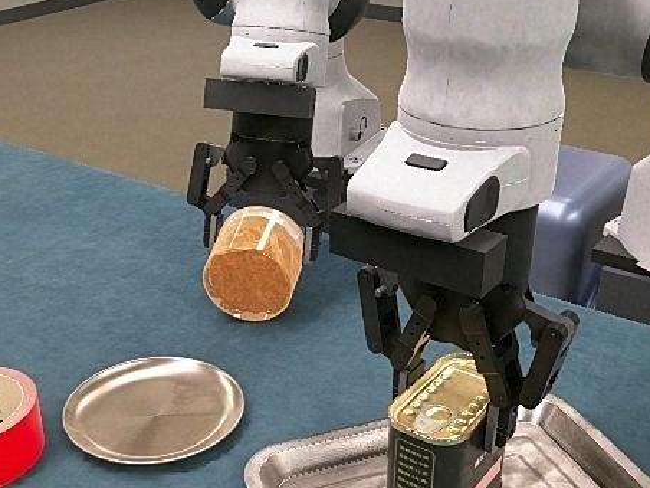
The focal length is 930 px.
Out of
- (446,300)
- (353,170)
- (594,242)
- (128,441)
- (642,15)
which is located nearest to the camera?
(642,15)

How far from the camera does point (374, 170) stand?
47.8cm

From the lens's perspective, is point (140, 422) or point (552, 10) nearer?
point (552, 10)

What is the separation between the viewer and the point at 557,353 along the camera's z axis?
52.6 cm

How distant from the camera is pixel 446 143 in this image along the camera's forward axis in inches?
18.96

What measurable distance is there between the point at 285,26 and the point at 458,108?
1.180 ft

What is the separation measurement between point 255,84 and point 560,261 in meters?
0.447

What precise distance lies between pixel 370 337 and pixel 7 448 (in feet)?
0.882

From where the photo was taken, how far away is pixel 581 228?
1.034 m

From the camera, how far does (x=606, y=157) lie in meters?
1.154

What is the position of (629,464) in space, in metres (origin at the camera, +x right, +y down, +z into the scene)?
(0.210, 0.152, 0.648)

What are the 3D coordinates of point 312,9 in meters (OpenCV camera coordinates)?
(-0.011, -0.202, 0.810)

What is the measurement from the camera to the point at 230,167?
856 millimetres

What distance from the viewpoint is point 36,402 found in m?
0.669

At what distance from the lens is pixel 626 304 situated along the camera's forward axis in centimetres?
95.5

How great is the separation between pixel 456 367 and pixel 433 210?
0.206m

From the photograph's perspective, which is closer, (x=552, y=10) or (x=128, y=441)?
(x=552, y=10)
